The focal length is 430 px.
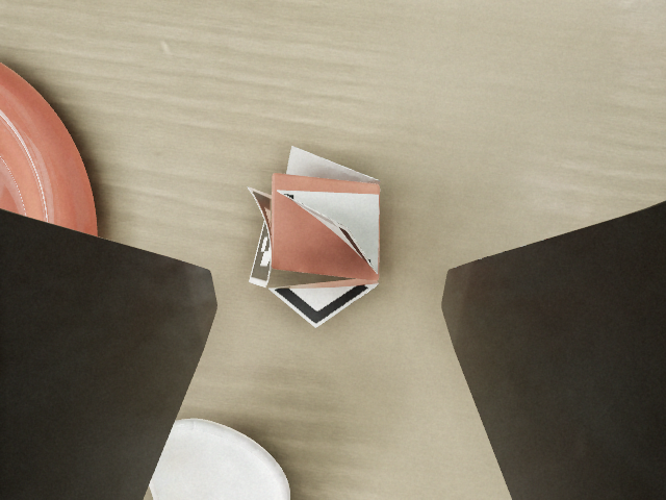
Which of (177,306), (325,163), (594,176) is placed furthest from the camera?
(594,176)

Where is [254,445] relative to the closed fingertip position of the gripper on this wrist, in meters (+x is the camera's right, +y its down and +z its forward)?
(-0.020, 0.043, 0.012)

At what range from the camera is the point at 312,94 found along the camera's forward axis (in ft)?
0.471

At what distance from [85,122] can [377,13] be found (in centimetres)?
10.4

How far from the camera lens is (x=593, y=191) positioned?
140mm

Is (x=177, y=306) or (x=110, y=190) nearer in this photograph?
(x=177, y=306)

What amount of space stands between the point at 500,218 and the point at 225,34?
109 millimetres

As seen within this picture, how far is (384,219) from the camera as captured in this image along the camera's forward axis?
0.467 ft

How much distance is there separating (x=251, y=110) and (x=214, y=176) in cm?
2.5

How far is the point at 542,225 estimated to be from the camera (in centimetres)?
14.1

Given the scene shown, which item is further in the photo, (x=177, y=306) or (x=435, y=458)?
(x=435, y=458)

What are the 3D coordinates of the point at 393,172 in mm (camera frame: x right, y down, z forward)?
(20, -25, 142)

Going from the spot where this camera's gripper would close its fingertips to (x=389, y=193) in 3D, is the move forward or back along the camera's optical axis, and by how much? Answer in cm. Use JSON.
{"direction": "forward", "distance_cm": 3.9}

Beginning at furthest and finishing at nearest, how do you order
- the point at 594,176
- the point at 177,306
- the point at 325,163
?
the point at 594,176, the point at 325,163, the point at 177,306

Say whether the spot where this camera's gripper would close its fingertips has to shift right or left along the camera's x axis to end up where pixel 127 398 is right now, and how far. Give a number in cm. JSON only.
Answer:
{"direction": "left", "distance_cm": 2.9}

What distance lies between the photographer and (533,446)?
2.42 inches

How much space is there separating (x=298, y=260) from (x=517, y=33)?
0.105m

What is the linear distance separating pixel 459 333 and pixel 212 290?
5.6 centimetres

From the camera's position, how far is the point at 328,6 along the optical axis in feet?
0.471

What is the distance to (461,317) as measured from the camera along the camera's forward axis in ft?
0.294

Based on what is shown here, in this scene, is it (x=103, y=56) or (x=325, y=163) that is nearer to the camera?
(x=325, y=163)

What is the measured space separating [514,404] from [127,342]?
0.059 m

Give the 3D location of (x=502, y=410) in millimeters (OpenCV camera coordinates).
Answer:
(28, 26, 71)

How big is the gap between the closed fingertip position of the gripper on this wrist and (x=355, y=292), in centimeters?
1.5

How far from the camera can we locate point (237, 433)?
0.114 meters

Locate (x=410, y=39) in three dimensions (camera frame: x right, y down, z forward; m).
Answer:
(0.026, -0.069, 0.143)

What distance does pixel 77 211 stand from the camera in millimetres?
136
